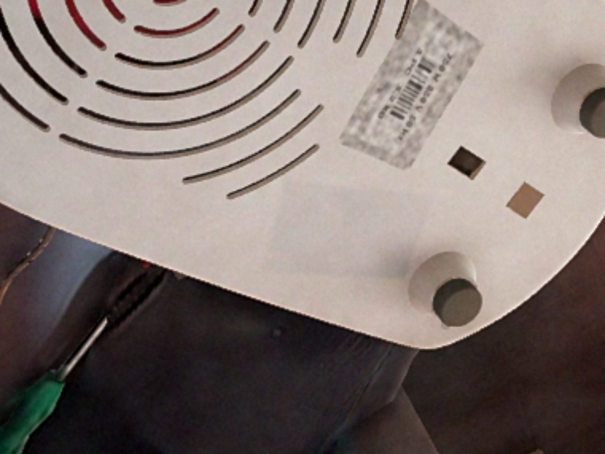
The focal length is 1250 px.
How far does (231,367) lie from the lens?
44.4 centimetres

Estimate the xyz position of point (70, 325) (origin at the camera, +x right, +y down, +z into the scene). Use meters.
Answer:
(-0.083, 0.035, 0.456)

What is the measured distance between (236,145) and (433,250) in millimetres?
88

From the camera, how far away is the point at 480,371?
545 millimetres

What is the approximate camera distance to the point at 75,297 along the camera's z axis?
1.474ft

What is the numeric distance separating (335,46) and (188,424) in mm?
148

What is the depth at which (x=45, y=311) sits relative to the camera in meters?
0.449

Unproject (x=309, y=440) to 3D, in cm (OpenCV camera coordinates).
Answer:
(0.3, 8.0, 47.4)

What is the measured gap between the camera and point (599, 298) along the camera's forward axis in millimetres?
541

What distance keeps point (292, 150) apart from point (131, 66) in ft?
0.201

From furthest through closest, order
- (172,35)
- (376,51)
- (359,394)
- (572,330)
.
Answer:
(572,330) → (359,394) → (376,51) → (172,35)

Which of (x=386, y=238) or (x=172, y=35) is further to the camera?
(x=386, y=238)

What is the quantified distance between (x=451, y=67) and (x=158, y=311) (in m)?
0.131

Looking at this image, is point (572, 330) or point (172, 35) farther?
point (572, 330)

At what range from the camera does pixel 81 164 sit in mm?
379

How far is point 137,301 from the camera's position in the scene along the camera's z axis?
1.443 feet

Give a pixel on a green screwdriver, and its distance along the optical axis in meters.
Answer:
(5, 448), 0.465 meters

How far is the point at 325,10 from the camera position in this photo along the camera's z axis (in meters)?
0.382
